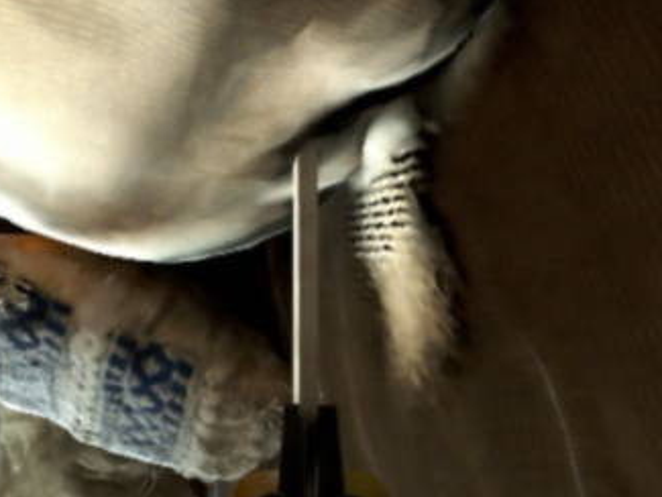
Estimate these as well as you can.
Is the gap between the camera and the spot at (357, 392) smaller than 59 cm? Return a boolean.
true

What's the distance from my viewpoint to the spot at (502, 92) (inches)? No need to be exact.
7 in

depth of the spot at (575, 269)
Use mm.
163 mm

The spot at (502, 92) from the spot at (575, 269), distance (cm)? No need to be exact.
8 cm

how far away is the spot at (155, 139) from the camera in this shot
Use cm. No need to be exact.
19 cm

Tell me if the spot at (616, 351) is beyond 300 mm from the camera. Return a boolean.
false

